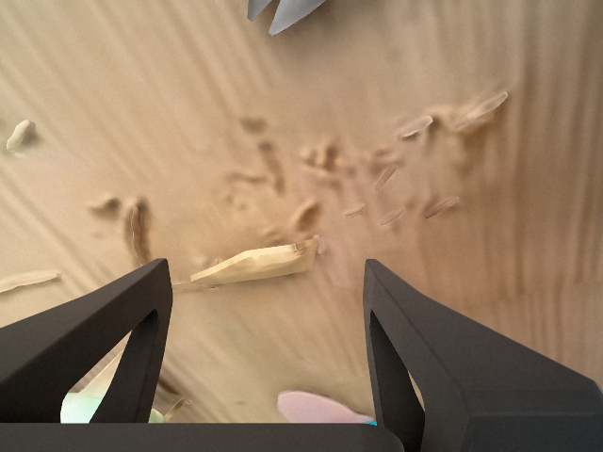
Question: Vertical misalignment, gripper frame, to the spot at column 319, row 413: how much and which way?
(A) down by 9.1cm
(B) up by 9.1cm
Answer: A

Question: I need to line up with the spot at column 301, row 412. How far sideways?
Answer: right by 0.9cm

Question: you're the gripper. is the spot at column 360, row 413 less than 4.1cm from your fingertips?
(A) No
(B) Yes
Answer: A

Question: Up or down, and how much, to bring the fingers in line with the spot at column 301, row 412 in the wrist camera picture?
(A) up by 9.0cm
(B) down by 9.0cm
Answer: B

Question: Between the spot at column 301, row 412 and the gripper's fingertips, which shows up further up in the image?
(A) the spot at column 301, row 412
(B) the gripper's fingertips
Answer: B

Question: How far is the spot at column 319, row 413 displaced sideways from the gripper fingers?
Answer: right by 1.7cm

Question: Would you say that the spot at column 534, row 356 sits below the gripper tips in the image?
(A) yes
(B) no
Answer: A

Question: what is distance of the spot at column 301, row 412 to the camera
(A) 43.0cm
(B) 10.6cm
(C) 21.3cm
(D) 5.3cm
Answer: C

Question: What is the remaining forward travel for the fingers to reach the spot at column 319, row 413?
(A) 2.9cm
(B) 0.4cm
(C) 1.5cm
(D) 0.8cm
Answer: A

